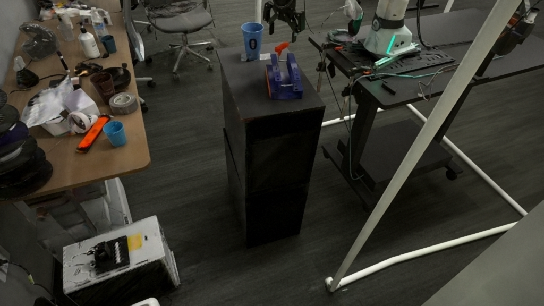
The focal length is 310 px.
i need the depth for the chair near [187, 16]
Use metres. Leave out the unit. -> 2.71
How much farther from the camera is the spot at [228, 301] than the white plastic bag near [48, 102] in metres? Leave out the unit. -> 0.25
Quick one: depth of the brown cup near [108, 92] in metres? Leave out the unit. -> 1.43
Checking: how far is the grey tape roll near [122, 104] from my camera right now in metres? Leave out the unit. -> 1.42
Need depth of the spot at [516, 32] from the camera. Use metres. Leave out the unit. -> 0.81
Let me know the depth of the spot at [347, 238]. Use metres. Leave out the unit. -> 1.86
